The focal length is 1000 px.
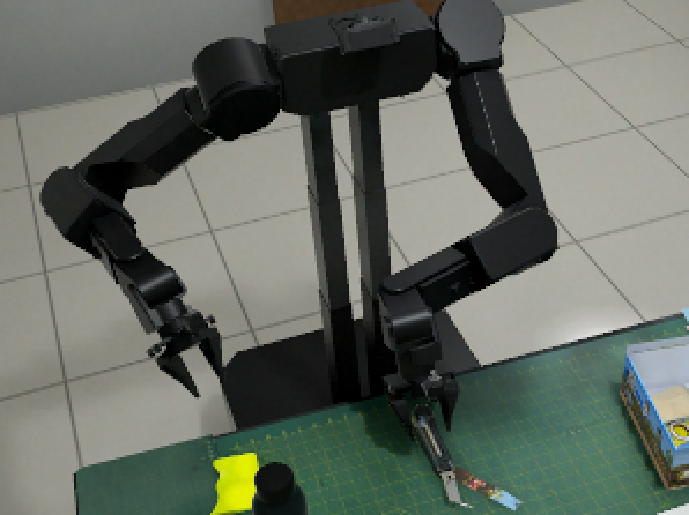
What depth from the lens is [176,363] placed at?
1.512 metres

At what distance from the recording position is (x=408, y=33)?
64.35 inches

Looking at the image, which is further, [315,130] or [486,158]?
[315,130]

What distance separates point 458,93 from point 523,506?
689 millimetres

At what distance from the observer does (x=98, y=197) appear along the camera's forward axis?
1.677 m

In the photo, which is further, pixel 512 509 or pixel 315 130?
pixel 315 130

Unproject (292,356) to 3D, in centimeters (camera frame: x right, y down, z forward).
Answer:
(-12.9, 24.8, 250.1)

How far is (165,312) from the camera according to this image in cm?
152.2

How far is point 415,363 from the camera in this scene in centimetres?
148.2

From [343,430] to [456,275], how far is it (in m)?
0.308

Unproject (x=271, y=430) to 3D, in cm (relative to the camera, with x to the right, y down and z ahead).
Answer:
(-11.7, 27.9, 160.9)

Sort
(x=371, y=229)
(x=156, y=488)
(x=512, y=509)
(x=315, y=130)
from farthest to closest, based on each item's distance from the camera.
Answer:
1. (x=371, y=229)
2. (x=315, y=130)
3. (x=156, y=488)
4. (x=512, y=509)

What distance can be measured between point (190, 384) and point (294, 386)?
35.63 inches

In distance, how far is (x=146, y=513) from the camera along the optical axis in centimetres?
149.8

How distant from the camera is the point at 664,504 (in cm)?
142.7

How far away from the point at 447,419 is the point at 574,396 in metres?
0.239

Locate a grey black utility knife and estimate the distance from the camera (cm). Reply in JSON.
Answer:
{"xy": [440, 460], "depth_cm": 150.5}

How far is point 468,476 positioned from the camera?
149.7 centimetres
